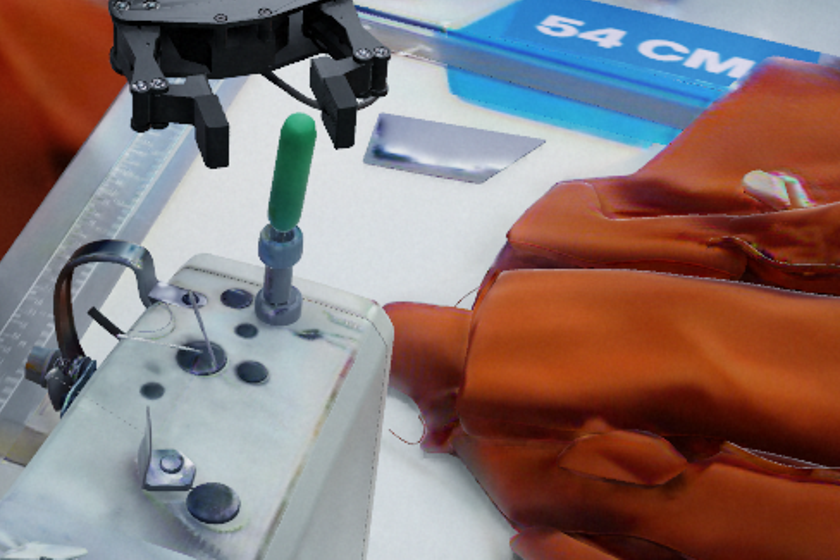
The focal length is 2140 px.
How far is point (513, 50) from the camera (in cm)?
131.3
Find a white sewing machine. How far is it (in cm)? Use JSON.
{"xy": [245, 460], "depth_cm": 71.0}
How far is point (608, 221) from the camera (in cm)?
114.0
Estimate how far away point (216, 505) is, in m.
0.689
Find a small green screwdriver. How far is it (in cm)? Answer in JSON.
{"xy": [290, 216], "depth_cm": 72.4}
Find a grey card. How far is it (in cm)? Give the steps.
Location: (472, 149)
Edges: (370, 138), (514, 162)
Apparent size = √((514 - 370)² + (162 - 138)²) = 146 px
Actual size ≈ 8.3 cm
Distance from the camera = focal length · actual size / apparent size = 2140 · 8.3 / 146 = 121.7 cm
